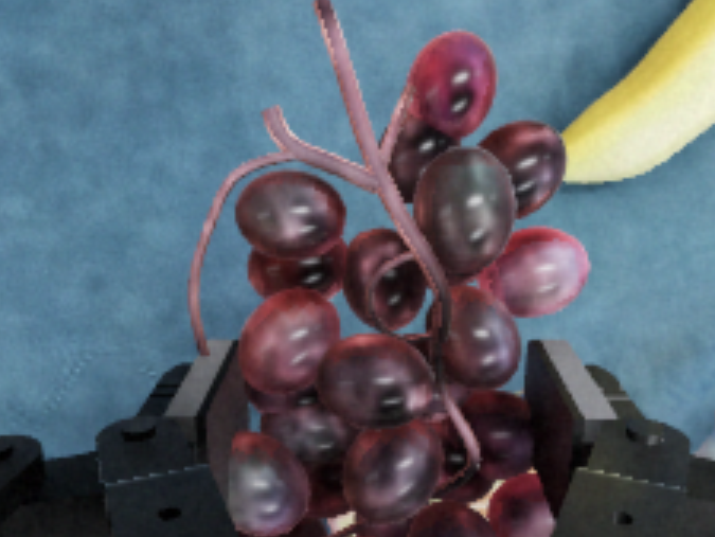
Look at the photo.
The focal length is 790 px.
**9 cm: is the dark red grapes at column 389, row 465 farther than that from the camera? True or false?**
true

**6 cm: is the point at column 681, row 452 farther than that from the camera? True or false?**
true

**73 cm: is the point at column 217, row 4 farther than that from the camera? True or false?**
false

